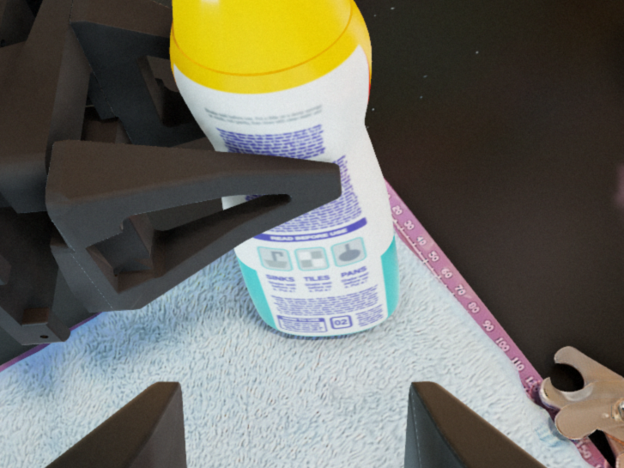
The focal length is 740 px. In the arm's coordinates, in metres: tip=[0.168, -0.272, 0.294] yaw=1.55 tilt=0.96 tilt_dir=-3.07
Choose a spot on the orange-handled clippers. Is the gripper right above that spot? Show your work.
Orange-handled clippers: at (599, 383)
Where the gripper would land: below the image
Error right in the image ≈ 0.094 m
Error up in the image ≈ 0.073 m
Image right, in the arm's axes = (cos(yaw), sin(yaw)) = (cos(1.55), sin(1.55)) = (0.021, 1.000)
Image up, in the arm's axes = (-sin(yaw), cos(yaw)) = (-1.000, 0.021)
Move = error right × image right + error up × image up = 0.094 × (0.021, 1.000) + 0.073 × (-1.000, 0.021) = (-0.071, 0.096) m
Target = tip + move = (0.168, -0.272) + (-0.071, 0.096) = (0.097, -0.176) m
Distance to move = √((-0.071)² + 0.096²) = 0.119 m
Lined up (within 0.02 m)? 0.119 ≥ 0.02, so no
